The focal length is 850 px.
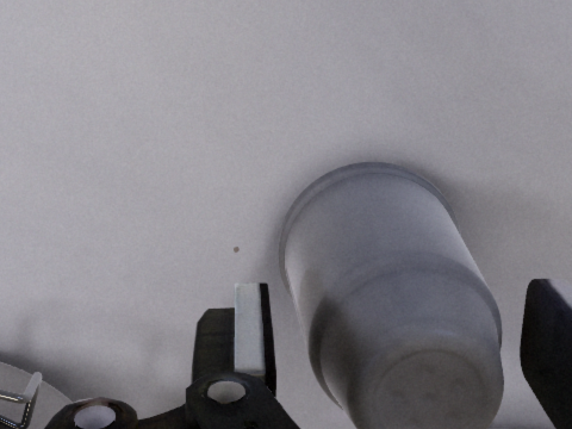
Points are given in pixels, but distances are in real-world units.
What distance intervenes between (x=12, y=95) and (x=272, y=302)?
81mm

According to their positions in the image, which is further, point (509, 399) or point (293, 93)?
point (509, 399)

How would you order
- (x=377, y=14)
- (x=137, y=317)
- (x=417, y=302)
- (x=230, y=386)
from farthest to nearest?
(x=137, y=317)
(x=377, y=14)
(x=417, y=302)
(x=230, y=386)

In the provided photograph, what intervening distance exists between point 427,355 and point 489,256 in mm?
79

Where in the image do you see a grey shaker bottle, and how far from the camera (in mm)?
[414, 349], 144 mm

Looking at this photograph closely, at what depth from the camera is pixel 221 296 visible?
217mm

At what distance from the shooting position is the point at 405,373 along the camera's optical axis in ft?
0.48

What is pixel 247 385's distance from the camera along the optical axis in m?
0.12

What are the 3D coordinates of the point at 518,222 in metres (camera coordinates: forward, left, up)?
(0.215, -0.059, -0.002)

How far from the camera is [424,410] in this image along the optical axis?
0.15 metres

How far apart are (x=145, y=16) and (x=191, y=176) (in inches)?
1.56

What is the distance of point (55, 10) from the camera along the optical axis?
0.625 feet

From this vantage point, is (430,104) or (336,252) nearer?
(336,252)

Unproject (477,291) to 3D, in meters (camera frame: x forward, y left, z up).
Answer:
(0.160, -0.036, -0.015)

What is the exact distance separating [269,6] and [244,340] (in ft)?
0.29

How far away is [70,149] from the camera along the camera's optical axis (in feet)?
0.66

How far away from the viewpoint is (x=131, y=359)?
0.726ft

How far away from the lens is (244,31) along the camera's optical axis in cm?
19.5
